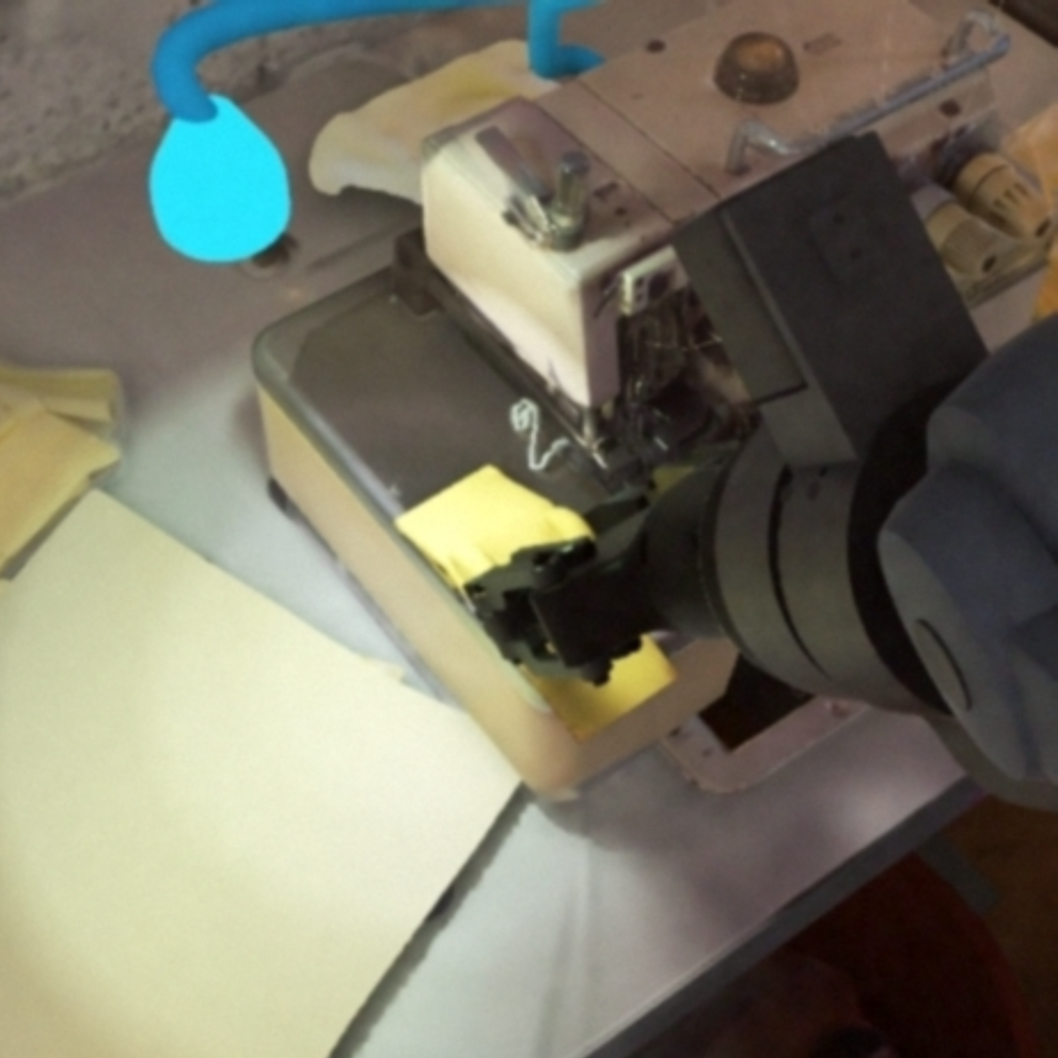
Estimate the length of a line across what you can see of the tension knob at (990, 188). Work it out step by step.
True size ~ 4.1 cm
Edges: (962, 160), (1041, 240)
Apparent size = sqrt((1041 - 962)**2 + (240 - 160)**2) = 112 px
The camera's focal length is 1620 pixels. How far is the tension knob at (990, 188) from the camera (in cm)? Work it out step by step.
Distance from the camera = focal length * true size / apparent size = 1620 * 4.1 / 112 = 59.3 cm
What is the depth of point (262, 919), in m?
0.612
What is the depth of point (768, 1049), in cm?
95.5
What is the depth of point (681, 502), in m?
0.430
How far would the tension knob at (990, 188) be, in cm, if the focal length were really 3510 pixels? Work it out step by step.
Distance from the camera = focal length * true size / apparent size = 3510 * 4.1 / 112 = 128.5 cm
